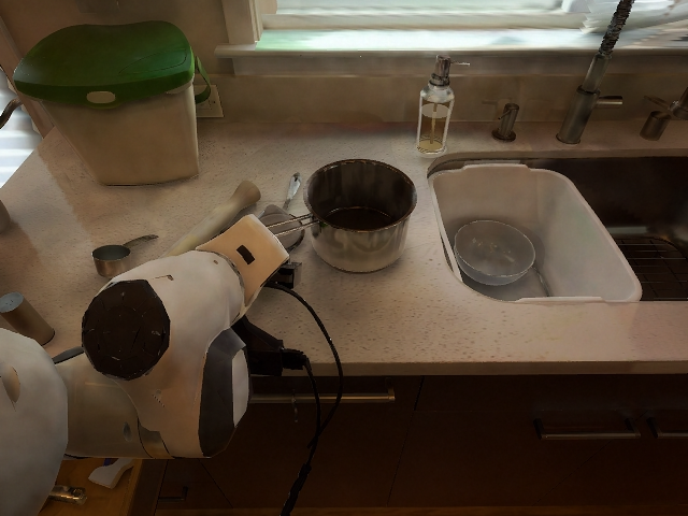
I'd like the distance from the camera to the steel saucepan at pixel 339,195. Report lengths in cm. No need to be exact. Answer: 75
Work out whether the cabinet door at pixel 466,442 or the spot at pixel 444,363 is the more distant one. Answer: cabinet door at pixel 466,442
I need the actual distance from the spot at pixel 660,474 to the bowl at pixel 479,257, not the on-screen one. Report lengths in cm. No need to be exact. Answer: 65
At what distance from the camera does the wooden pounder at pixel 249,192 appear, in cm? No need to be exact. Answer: 76
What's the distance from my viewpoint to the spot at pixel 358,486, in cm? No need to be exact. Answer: 104
